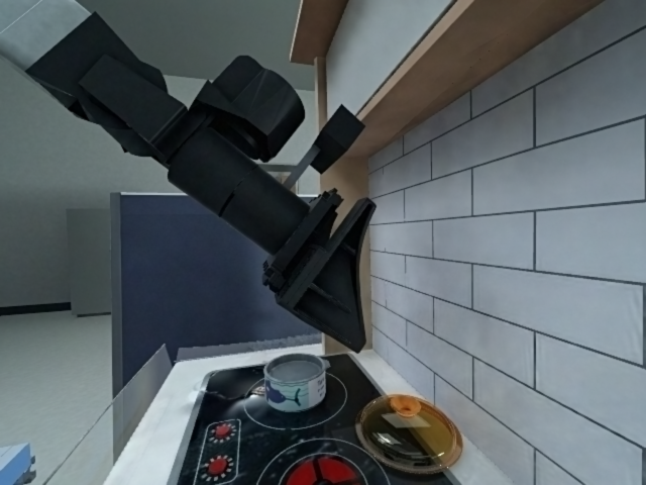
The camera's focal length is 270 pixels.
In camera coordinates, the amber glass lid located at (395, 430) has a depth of 21.1 cm.
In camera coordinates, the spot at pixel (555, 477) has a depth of 16.1 cm.
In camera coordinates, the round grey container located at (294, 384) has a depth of 26.1 cm.
